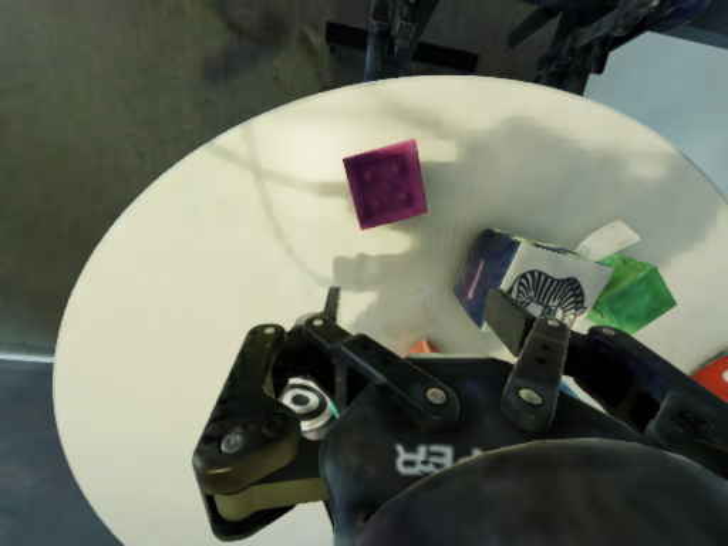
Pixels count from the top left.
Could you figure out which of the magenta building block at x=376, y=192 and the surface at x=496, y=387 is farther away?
the magenta building block at x=376, y=192
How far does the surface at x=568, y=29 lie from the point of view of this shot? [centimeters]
approximately 29.7 cm
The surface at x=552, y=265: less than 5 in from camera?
no
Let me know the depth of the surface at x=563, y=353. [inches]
approximately 3.6 in
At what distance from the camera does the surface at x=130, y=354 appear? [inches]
approximately 12.0 in
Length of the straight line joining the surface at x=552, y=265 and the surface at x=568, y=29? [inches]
approximately 11.3 in
